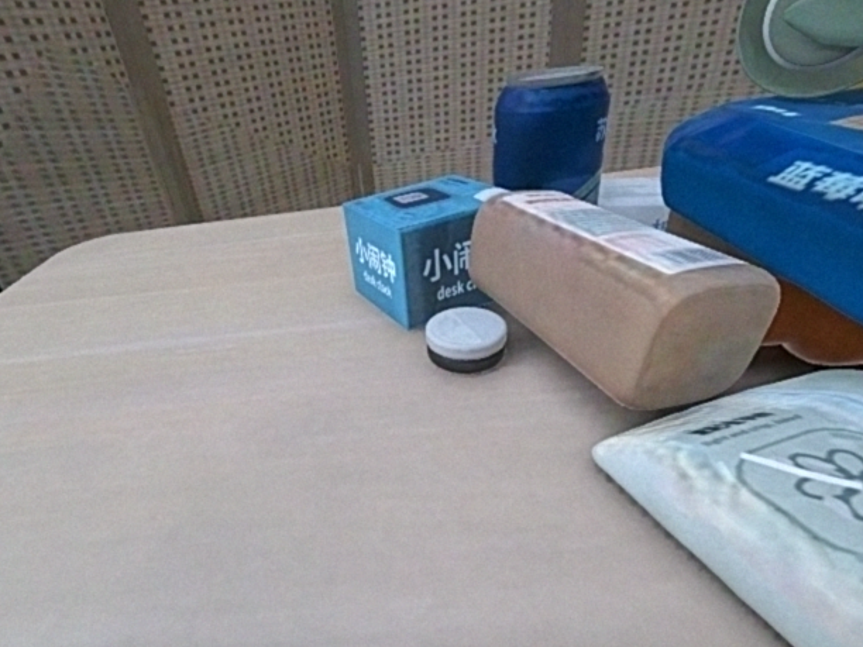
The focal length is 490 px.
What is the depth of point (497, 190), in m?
0.284
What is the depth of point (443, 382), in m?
0.246
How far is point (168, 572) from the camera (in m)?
0.173
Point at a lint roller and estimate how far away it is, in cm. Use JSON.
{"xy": [822, 34], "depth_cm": 19.5}
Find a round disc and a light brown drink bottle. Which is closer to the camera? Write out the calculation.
Round disc: pixel (475, 351), depth ~ 23.9 cm
Light brown drink bottle: pixel (678, 309), depth ~ 15.9 cm
Depths: 15.9 < 23.9
Closer: light brown drink bottle
